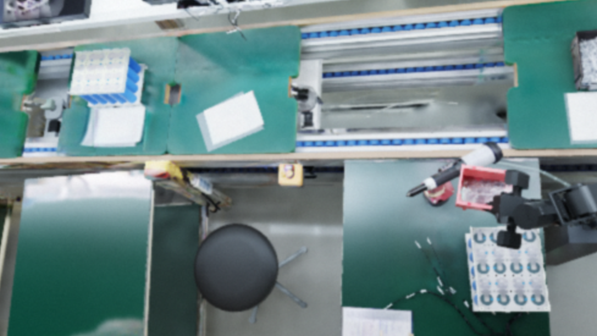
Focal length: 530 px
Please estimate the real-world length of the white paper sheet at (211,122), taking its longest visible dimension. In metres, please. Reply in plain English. Around 0.23 m long.
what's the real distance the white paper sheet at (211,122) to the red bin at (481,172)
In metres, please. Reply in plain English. My estimate is 0.97 m.
